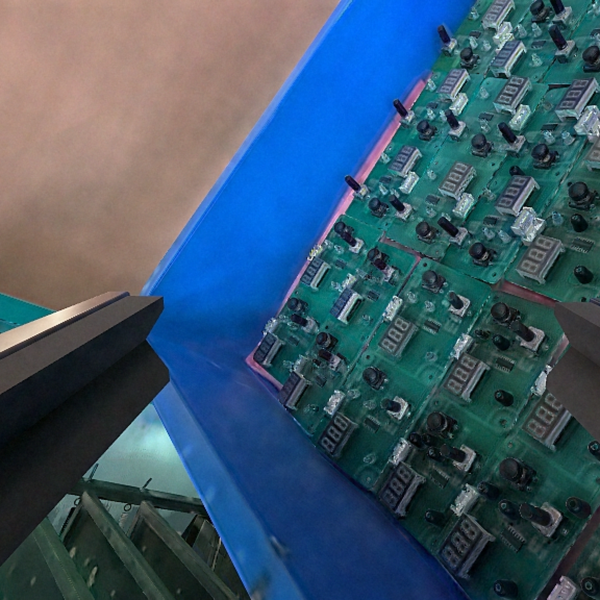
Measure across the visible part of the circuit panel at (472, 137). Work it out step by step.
Real span ≈ 13.6 cm
Edge pixels: (403, 245), (512, 75)
Span in the image = √((512 - 403)² + (245 - 75)²) = 202 px
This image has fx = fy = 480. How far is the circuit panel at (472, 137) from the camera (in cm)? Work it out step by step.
Depth = focal length · real span / span in the image = 480 · 13.6 / 202 = 32.3 cm
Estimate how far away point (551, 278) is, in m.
0.254
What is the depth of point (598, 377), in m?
0.089
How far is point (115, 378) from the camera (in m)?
0.087
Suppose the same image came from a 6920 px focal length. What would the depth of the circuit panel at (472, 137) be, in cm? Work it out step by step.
Depth = focal length · real span / span in the image = 6920 · 13.6 / 202 = 465.9 cm
